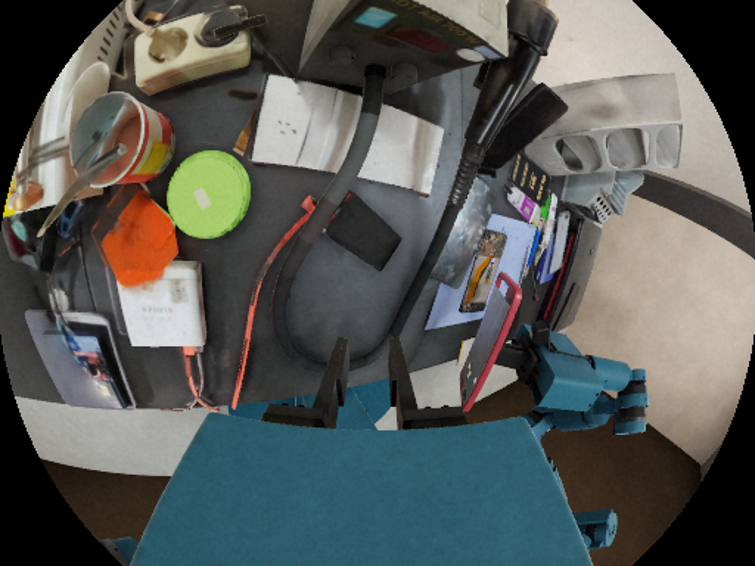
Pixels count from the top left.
Prompt: In which lateral direction, left or right, does the light blue rectangular sheet @ (503,224) sit relative to the gripper?
Response: The light blue rectangular sheet @ (503,224)? right.

Prompt: In which lateral direction, left or right, does the point at (201,339) sit relative to the gripper?
Response: The point at (201,339)? left.

Prompt: In which lateral direction, left or right, does the point at (499,323) sit relative to the gripper?
Response: The point at (499,323)? right.

Prompt: In which lateral direction, left or right, does the point at (356,279) sit relative to the gripper?
Response: The point at (356,279)? left.

Prompt: Would the light blue rectangular sheet @ (503,224) remain out ahead of the end effector after it moves 19 centimetres forward?
Response: yes

